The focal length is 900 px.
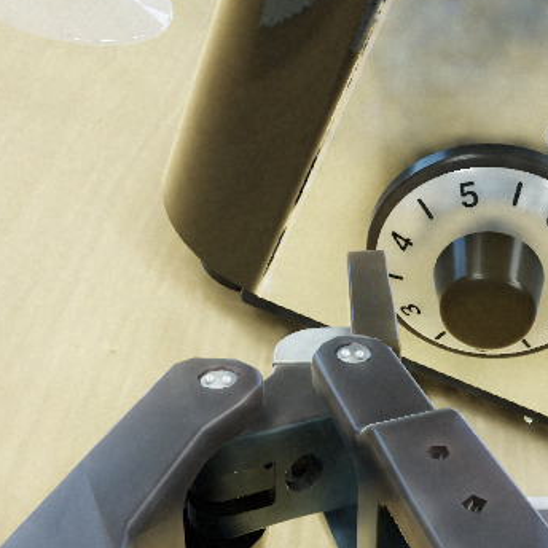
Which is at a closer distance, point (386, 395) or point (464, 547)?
point (464, 547)

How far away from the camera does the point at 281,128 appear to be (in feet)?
0.600

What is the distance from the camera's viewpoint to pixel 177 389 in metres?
0.118

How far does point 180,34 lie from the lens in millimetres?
320

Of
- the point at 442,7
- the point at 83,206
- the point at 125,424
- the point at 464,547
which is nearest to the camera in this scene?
the point at 464,547

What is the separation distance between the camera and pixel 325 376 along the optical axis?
120 mm

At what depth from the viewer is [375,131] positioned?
0.176m

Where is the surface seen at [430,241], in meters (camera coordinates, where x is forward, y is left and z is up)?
(0.179, -0.031, 0.007)

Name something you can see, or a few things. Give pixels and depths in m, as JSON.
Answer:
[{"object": "clear wine glass", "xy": [90, 2], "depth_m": 0.298}]

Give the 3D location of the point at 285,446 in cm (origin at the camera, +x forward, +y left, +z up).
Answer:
(12.1, -0.2, -2.3)

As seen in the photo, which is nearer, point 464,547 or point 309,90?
point 464,547

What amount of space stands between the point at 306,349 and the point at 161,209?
11.5 cm

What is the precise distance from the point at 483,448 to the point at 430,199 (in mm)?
85

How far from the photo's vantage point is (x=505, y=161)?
0.168 meters

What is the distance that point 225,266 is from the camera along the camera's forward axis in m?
0.209

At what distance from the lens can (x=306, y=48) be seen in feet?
0.562

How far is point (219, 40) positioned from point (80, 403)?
80mm
